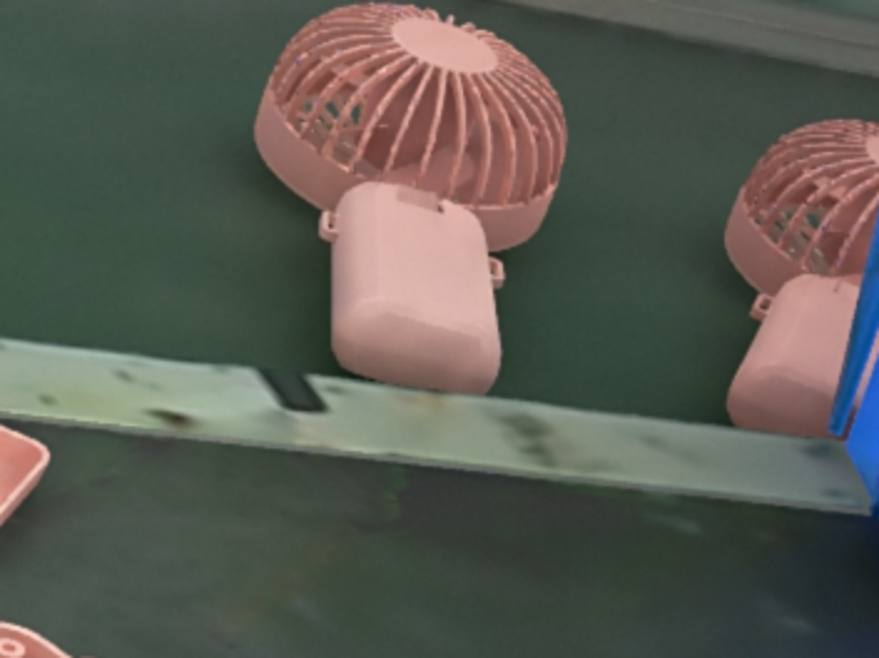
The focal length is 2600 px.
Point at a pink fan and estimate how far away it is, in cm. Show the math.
Position in the image: (449, 115)
Opposite edges: (259, 149), (532, 235)
Span in the image = sqrt((532 - 259)**2 + (235 - 149)**2) = 286 px
Actual span ~ 8.2 cm
Distance = focal length * actual span / span in the image = 2600 * 8.2 / 286 = 74.5 cm
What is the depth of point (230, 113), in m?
0.793
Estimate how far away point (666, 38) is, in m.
1.006
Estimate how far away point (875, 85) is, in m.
1.032
